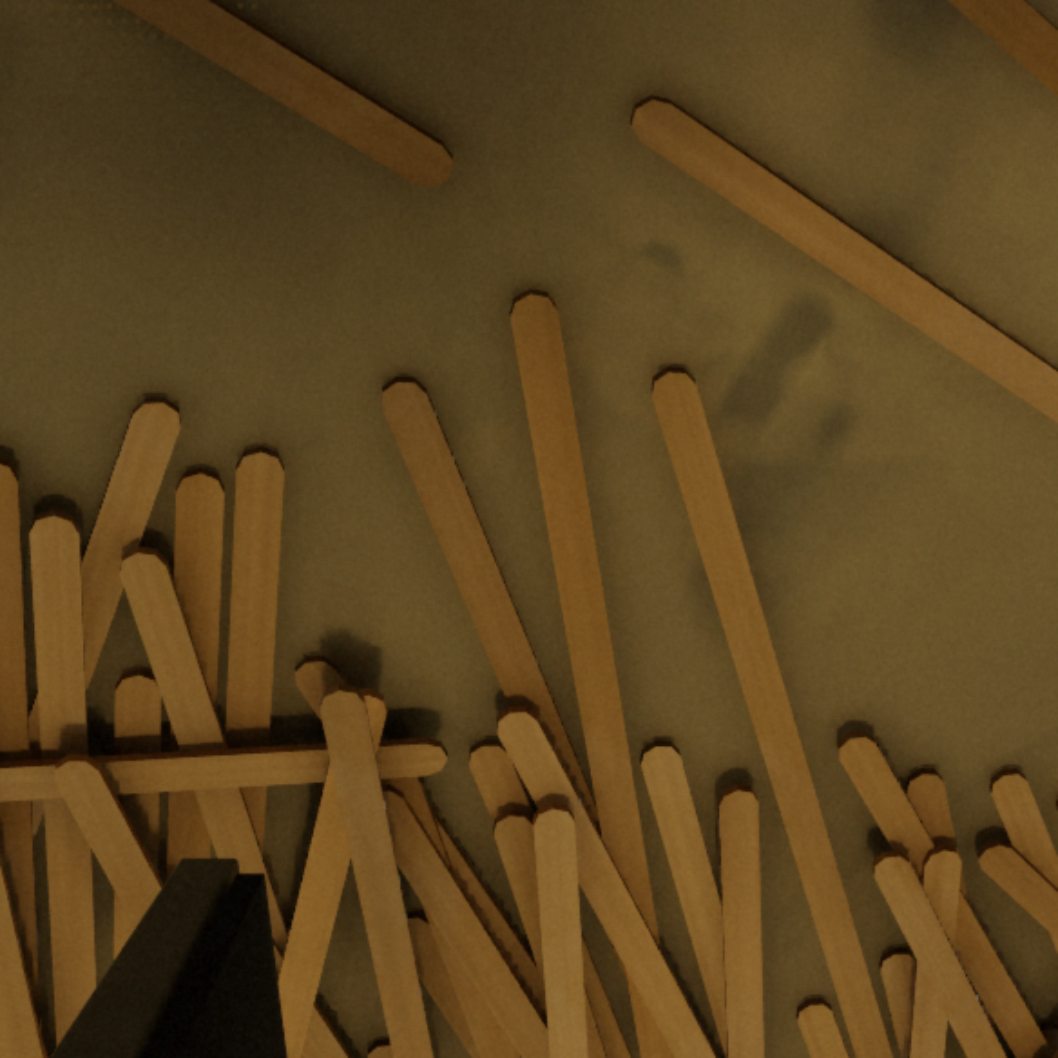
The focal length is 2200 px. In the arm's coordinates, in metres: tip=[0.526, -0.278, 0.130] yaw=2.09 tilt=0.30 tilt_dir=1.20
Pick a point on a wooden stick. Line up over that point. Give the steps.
Wooden stick: at (187, 4)
Spot straight below the gripper: (640, 241)
Error right in the image: about -0.047 m
Error up in the image: about 0.033 m
Image right, in the arm's axes = (cos(yaw), sin(yaw)) = (cos(2.09), sin(2.09)) = (-0.496, 0.868)
Image up, in the arm's axes = (-sin(yaw), cos(yaw)) = (-0.868, -0.496)
Move = error right * image right + error up * image up = -0.047 * (-0.496, 0.868) + 0.033 * (-0.868, -0.496) = (-0.005, -0.057) m
New position = tip + move = (0.526, -0.278) + (-0.005, -0.057) = (0.521, -0.335) m
Length of the move = sqrt((-0.005)^2 + (-0.057)^2) = 0.057 m
Lined up to begin with (within 0.02 m)? 0.057 >= 0.02, so no
